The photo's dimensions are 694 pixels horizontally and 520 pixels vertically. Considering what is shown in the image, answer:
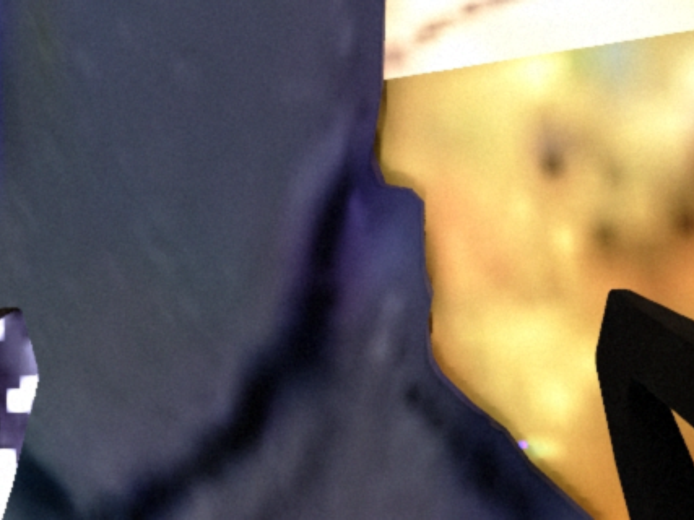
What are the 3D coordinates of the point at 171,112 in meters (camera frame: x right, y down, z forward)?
(-0.050, -0.042, 0.231)

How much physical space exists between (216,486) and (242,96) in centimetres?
12.8

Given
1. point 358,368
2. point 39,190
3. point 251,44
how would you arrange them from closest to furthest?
point 251,44 → point 358,368 → point 39,190

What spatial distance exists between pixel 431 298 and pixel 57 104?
0.424 ft

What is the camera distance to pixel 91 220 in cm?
25.6

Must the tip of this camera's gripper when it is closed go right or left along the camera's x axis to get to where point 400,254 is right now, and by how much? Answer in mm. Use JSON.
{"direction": "right", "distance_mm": 21}

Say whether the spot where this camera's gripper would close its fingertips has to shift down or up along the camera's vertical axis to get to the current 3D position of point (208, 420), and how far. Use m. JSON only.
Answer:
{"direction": "down", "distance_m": 0.040}

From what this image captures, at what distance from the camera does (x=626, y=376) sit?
0.12 metres

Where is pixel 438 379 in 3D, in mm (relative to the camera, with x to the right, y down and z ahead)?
(27, 36, 246)

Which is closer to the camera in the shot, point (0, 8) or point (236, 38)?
point (236, 38)

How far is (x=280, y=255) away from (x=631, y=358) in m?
0.14

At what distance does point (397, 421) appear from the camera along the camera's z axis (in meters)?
0.24

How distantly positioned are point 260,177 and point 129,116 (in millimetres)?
44

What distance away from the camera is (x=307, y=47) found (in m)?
0.22

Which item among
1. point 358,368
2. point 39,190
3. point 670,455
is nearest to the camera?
point 670,455

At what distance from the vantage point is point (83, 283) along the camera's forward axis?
265 mm

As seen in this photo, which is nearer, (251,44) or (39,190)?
(251,44)

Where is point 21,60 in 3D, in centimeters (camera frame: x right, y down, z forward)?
(-10.4, -6.4, 26.2)

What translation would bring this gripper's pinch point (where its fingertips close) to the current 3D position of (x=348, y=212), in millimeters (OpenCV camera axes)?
(6, -25, 109)

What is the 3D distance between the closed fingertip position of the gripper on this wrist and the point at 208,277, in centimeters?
12.0

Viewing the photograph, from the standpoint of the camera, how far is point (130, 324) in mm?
260

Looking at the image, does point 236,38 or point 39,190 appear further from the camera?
point 39,190

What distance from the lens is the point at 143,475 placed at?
11.14 inches

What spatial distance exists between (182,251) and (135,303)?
2.8 centimetres

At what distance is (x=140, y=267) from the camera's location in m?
0.25

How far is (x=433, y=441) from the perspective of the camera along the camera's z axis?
24.2 cm

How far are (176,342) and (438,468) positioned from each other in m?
0.09
